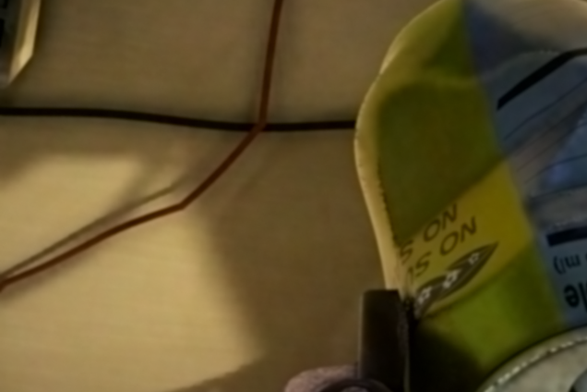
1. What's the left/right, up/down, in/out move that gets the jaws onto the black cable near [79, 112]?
15.1 centimetres left, 1.1 centimetres up, 14.6 centimetres forward
